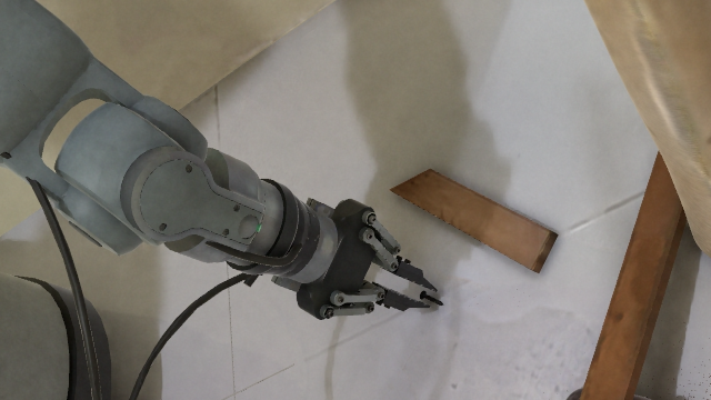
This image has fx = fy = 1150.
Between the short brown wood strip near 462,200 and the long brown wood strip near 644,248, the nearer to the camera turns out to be the long brown wood strip.
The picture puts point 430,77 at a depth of 1041 mm.
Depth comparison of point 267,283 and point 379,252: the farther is point 267,283.
